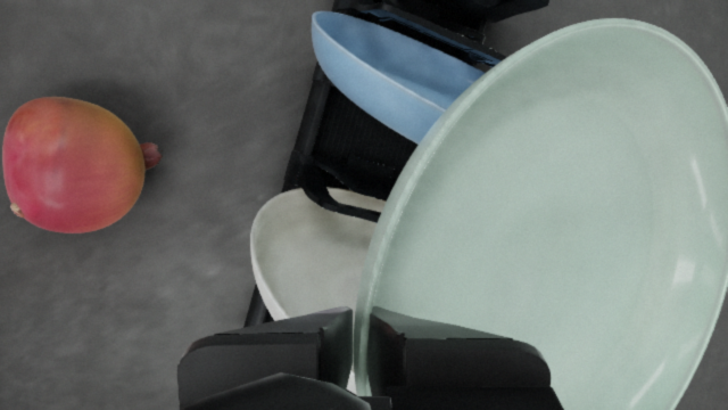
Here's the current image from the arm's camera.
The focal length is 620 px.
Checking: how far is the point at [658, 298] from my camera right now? 29 centimetres
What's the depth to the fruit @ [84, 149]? 32 centimetres
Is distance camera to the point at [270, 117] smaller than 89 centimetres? yes
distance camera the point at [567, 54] 22 centimetres
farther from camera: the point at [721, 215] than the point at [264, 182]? no
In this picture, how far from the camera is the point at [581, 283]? 26 centimetres
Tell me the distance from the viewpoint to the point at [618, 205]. 26 centimetres
